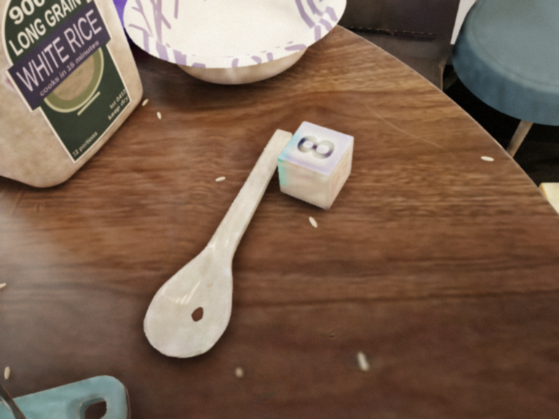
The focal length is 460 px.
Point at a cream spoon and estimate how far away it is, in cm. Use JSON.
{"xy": [176, 312], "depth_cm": 21.8}
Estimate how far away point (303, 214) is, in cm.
24.8
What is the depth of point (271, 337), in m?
0.210
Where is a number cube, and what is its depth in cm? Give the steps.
Position in the image: (304, 164)
Endpoints: (300, 199), (328, 128)
Span in pixels = √((328 - 300)² + (199 - 128)²) = 76 px
Physical span ≈ 4.0 cm
Depth = focal length × physical span / span in pixels = 460 × 4.0 / 76 = 24.2 cm
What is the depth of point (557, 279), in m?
0.218
